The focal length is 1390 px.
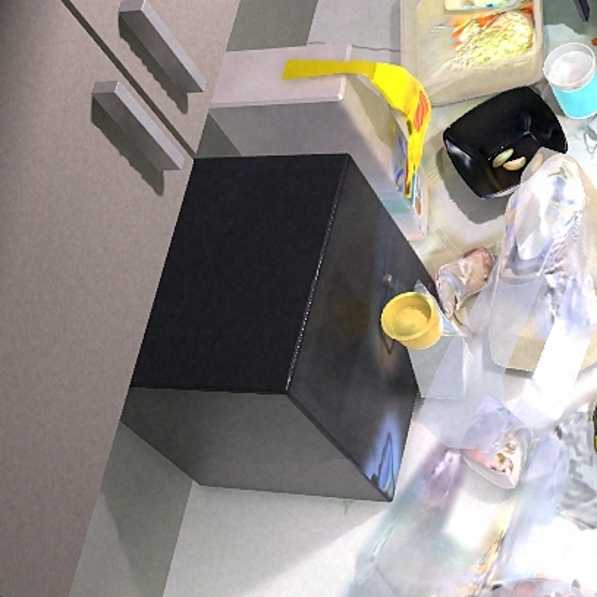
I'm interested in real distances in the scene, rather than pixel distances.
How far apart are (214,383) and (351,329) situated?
0.183m

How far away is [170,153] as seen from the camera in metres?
1.111

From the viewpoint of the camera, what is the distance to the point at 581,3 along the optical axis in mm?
1833

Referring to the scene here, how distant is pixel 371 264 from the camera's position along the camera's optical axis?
63.26 inches

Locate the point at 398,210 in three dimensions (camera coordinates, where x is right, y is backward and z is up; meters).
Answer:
(0.129, -1.797, 0.114)

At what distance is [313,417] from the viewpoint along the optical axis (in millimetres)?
1487

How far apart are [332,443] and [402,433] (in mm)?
193

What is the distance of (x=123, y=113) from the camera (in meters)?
1.063

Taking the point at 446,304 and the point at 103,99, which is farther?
the point at 446,304

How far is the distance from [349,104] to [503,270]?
265mm

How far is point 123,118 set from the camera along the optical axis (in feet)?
3.509

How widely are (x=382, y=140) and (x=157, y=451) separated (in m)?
0.471

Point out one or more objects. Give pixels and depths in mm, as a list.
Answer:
- turquoise white cup (578, 65): 1840 mm

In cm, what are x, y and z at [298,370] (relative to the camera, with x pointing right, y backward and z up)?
(0.0, -145.0, -7.5)

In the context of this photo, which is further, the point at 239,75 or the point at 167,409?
the point at 239,75

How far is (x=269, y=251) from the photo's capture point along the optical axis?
1.524 meters

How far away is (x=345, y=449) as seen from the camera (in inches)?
61.55

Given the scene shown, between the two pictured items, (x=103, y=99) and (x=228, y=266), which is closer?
(x=103, y=99)
